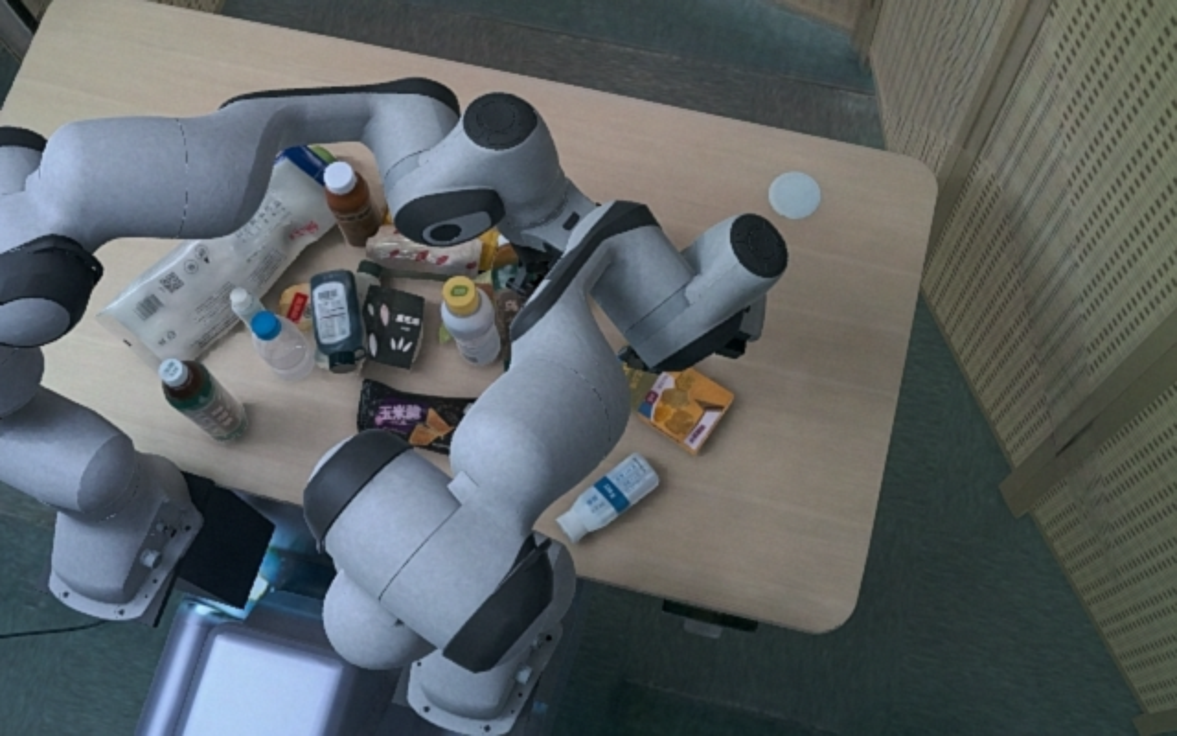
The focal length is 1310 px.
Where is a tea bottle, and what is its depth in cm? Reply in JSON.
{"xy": [208, 413], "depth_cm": 166.9}
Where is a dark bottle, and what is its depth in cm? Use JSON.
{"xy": [333, 333], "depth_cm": 174.1}
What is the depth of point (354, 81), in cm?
195.8
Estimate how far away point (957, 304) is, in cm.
235.7
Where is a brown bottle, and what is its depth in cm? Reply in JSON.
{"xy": [365, 216], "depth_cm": 177.7}
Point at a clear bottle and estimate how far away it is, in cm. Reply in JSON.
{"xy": [298, 359], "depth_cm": 174.7}
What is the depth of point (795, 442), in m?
1.740
